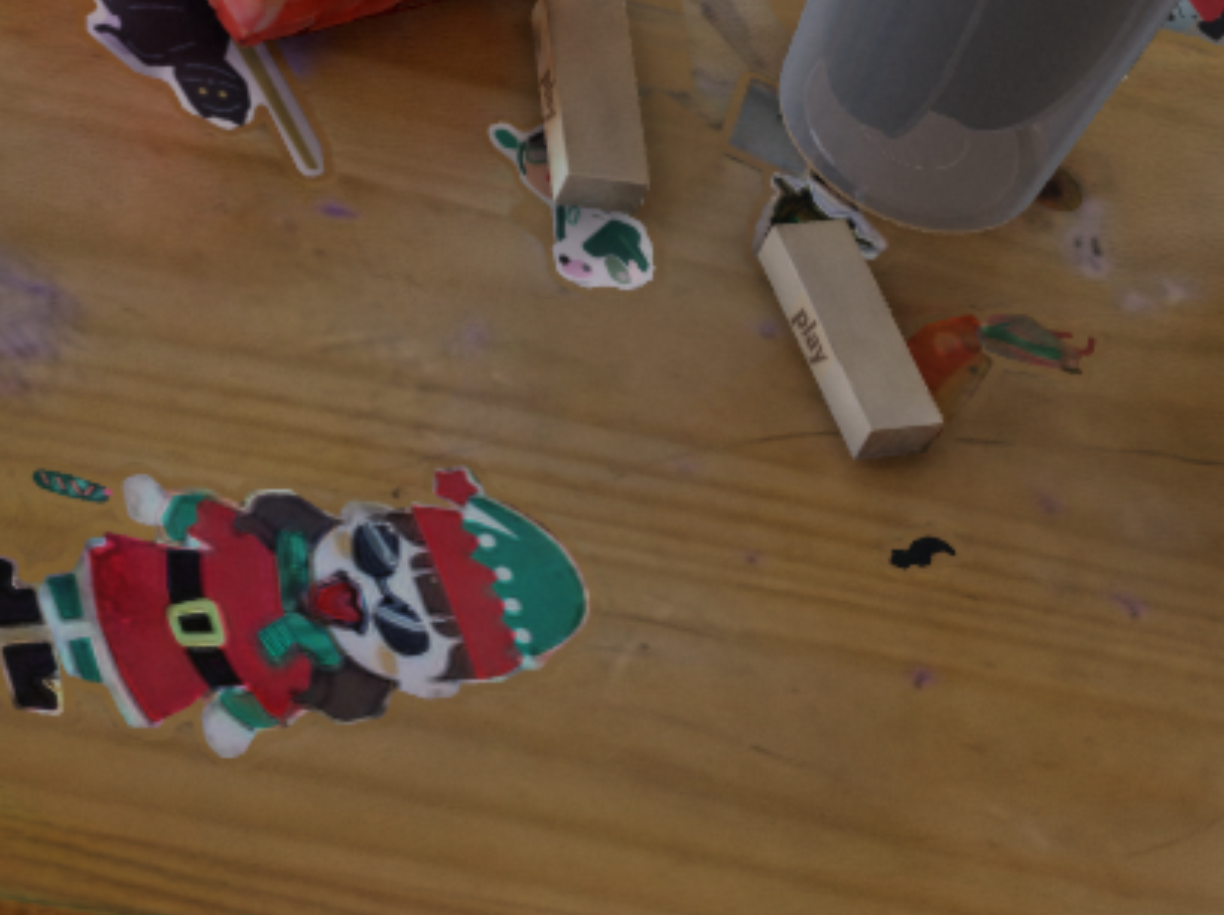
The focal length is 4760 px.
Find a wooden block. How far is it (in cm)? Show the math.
Position in the image: (578, 95)
Edges: (541, 105), (637, 93)
Size in pixels = sqrt((637 - 541)^2 + (105 - 93)^2) = 97 px
Real size ≈ 2.8 cm
Distance from the camera = focal length * real size / size in pixels = 4760 * 2.8 / 97 = 137.4 cm
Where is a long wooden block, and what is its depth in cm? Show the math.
Position in the image: (896, 400)
Edges: (794, 223), (906, 455)
Size in pixels = sqrt((906 - 794)^2 + (455 - 223)^2) = 258 px
Real size ≈ 7.8 cm
Distance from the camera = focal length * real size / size in pixels = 4760 * 7.8 / 258 = 143.9 cm
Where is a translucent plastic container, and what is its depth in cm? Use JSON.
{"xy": [908, 40], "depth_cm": 135.2}
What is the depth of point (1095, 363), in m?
1.399
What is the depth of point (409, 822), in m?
1.218
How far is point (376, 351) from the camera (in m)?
1.314
